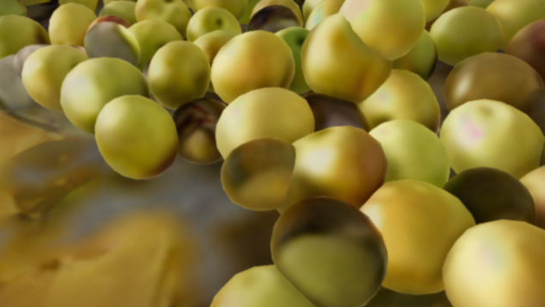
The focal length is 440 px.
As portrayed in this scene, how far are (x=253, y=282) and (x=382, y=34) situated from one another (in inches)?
4.38

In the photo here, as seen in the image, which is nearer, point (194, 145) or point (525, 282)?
point (525, 282)

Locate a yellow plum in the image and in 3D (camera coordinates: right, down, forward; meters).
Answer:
[509,282], at (0.062, 0.033, 0.115)

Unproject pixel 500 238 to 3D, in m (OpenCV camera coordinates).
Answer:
(0.063, 0.024, 0.123)

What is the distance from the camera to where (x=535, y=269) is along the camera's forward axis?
0.377ft

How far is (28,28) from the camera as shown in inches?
12.21

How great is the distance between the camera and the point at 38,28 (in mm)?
316

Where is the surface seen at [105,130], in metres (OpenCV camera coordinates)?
(-0.072, -0.010, 0.190)

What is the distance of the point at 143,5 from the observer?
291 mm

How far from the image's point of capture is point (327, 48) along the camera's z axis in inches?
7.23

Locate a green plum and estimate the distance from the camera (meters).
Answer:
(134,135), 0.186 meters

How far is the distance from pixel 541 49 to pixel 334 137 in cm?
11.7

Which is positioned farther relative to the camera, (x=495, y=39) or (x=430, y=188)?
(x=495, y=39)

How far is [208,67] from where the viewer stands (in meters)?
0.22

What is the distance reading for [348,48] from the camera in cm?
18.2

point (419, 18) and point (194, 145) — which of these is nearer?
point (419, 18)

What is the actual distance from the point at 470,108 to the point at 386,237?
0.07 meters

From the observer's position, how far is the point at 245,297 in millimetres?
121

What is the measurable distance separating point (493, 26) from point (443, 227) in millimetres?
130
